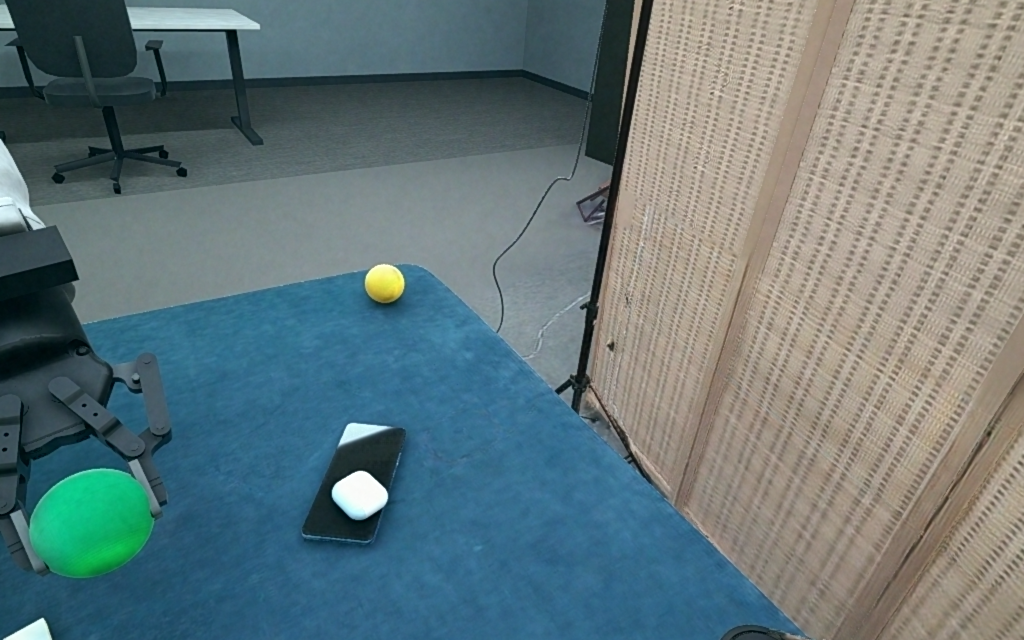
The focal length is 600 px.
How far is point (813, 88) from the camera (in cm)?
100.3
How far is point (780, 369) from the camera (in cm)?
117.3
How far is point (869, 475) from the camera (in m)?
1.026
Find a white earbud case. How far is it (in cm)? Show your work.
Pixel: (370, 496)
Edges: (344, 509), (375, 480)
Size in pixels = √((375 − 344)² + (509 − 480)²) = 42 px
Physical size ≈ 4.3 cm
Depth = focal length × physical size / size in pixels = 600 × 4.3 / 42 = 61.4 cm
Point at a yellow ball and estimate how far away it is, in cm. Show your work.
Pixel: (387, 276)
Edges: (365, 284), (403, 284)
Size in pixels = 403 − 365 = 38 px
Physical size ≈ 6.1 cm
Depth = focal length × physical size / size in pixels = 600 × 6.1 / 38 = 96.3 cm
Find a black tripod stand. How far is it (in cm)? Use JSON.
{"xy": [580, 380], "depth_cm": 138.4}
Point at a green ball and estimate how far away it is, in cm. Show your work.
Pixel: (114, 528)
Edges: (74, 475), (107, 572)
Size in pixels = √((107 − 74)² + (572 − 475)²) = 102 px
Physical size ≈ 6.1 cm
Depth = focal length × physical size / size in pixels = 600 × 6.1 / 102 = 35.9 cm
